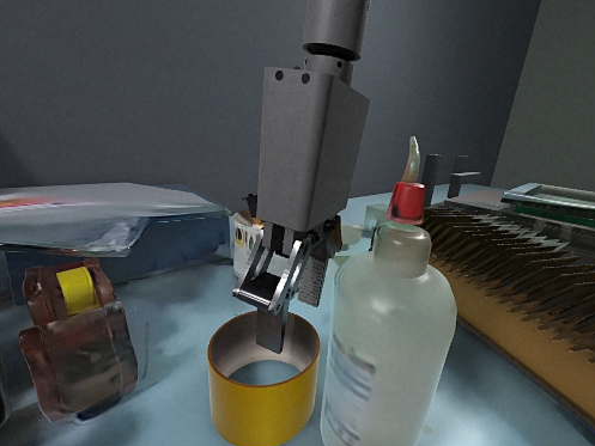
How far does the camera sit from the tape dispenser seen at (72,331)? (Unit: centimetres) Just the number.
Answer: 20.5
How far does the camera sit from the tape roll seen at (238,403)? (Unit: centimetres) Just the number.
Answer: 19.0
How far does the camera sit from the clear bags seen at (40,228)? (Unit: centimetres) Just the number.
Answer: 28.5
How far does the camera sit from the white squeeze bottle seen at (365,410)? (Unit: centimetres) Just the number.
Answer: 15.1
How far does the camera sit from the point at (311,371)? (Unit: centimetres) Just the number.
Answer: 20.4
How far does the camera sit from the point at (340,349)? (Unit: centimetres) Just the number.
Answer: 15.9
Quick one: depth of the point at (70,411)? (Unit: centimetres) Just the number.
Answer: 22.5
